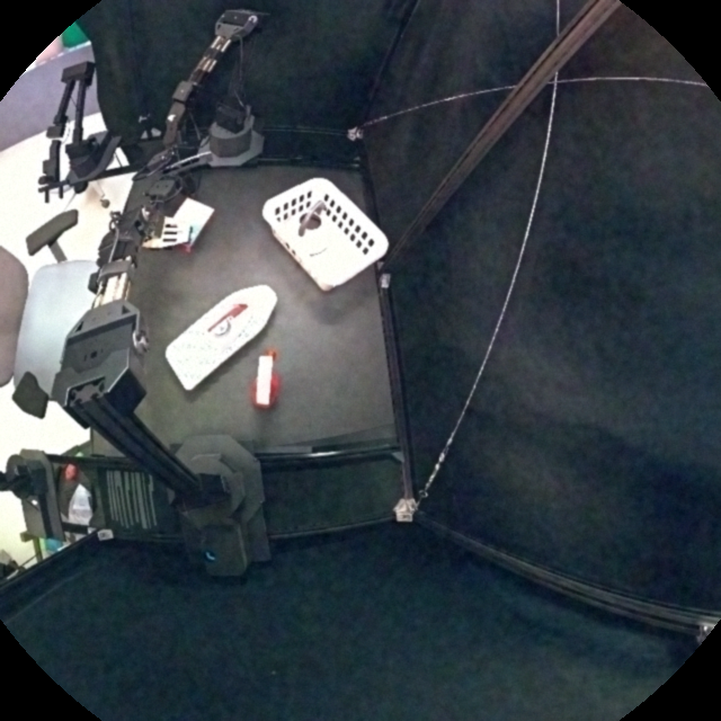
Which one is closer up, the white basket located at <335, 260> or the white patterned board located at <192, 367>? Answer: The white patterned board
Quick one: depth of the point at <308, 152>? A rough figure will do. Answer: Roughly 83 cm
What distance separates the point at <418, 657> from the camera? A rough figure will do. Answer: Roughly 19 cm
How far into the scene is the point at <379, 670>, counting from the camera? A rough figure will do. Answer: Roughly 19 cm
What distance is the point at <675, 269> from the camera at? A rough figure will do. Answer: Roughly 15 cm
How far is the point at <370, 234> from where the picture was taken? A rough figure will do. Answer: Roughly 70 cm
